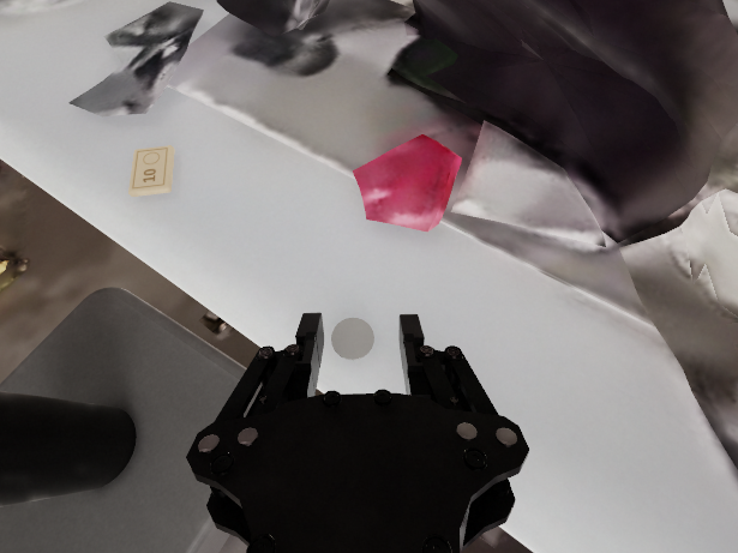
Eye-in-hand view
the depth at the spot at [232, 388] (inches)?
The camera is 24.9 inches from the spot at [232, 388].
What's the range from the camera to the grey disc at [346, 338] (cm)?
About 18.9 centimeters.
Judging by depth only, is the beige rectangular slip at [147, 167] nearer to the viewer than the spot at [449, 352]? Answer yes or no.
No
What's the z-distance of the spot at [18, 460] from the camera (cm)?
39.1 centimeters, roughly.
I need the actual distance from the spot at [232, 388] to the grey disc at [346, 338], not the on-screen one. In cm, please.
They're about 52.7 centimeters apart.
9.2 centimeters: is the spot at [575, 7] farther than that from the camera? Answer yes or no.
Yes
